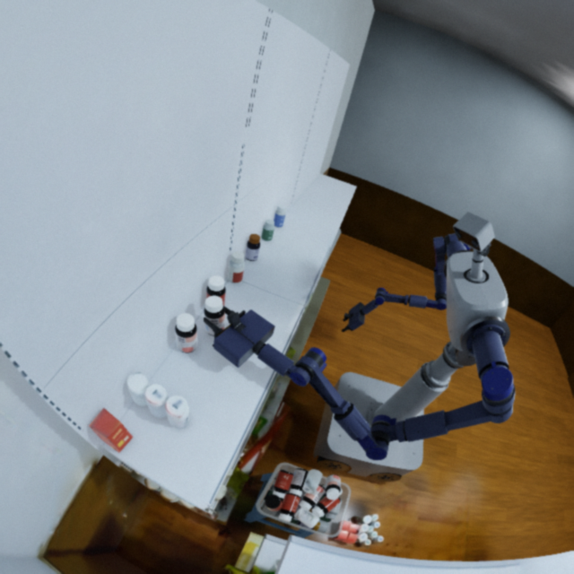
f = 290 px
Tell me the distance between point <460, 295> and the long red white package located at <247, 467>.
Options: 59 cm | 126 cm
126 cm
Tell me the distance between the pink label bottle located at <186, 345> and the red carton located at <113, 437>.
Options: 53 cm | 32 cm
32 cm
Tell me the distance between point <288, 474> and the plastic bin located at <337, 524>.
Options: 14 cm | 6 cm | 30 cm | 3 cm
30 cm
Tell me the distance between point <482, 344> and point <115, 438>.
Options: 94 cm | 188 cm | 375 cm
94 cm
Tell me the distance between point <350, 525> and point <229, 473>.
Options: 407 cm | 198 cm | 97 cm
97 cm
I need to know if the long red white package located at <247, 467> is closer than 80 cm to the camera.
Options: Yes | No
No
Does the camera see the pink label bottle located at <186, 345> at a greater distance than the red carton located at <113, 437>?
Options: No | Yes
Yes
